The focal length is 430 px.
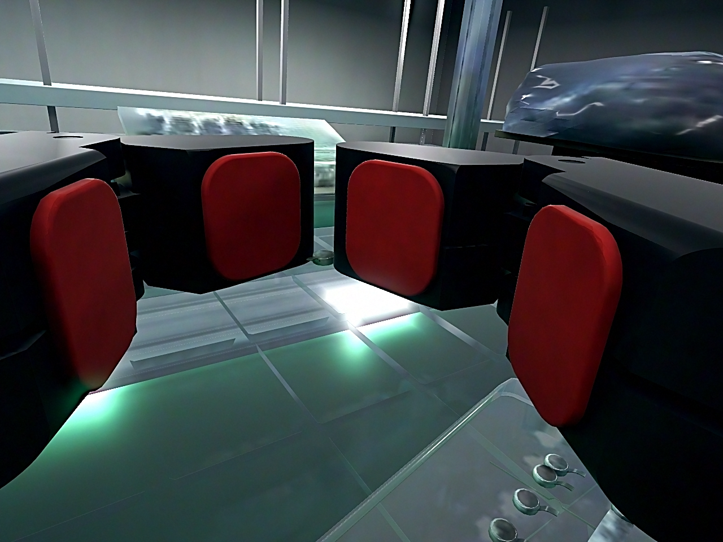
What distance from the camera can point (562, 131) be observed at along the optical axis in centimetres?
61.2

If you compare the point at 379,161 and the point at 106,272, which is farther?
the point at 379,161

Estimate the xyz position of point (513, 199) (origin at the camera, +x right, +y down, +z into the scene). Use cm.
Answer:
(3.8, -1.8, 10.8)

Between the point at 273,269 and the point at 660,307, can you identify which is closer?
the point at 660,307

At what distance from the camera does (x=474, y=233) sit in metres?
0.11

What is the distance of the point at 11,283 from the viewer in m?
0.06

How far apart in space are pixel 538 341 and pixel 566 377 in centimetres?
1.0

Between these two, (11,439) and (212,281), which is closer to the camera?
(11,439)

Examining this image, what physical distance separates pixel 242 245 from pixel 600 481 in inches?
3.70

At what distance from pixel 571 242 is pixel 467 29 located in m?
0.69

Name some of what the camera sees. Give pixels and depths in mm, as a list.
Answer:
- coin motor [528, 498]: 135 mm

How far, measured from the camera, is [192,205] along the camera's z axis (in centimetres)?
10.6

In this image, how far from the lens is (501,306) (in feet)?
0.38

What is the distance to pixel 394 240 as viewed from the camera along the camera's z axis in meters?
0.11

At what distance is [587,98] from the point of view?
0.57 m

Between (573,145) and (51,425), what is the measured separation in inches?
28.20

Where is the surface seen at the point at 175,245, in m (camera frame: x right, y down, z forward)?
(-0.048, -0.007, 0.112)

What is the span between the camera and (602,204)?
64 mm
